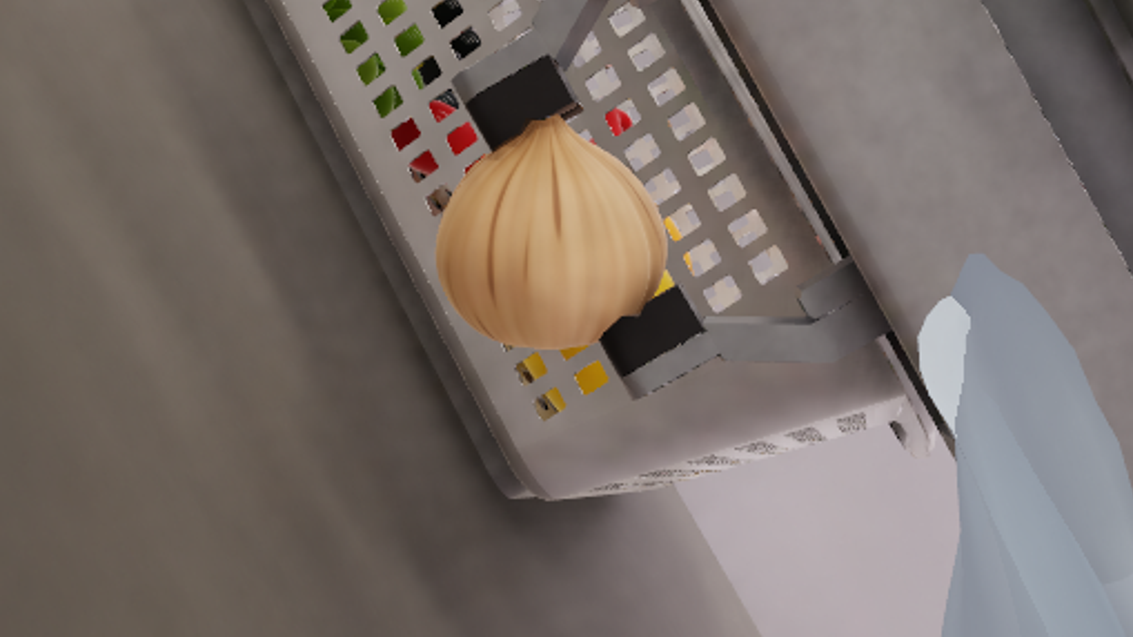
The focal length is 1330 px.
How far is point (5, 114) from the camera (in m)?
0.21
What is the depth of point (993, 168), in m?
0.22
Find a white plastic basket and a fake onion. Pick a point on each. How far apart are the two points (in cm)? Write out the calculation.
White plastic basket: pixel (706, 417), depth ≈ 33.3 cm
Fake onion: pixel (550, 190), depth ≈ 22.6 cm
Difference in the image plane ≈ 5.5 cm
Depth difference = 33.3 - 22.6 = 10.7 cm
Distance = √(difference in the image plane² + depth difference²) = √(5.5² + 10.7²) = 12.0 cm
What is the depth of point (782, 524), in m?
0.73
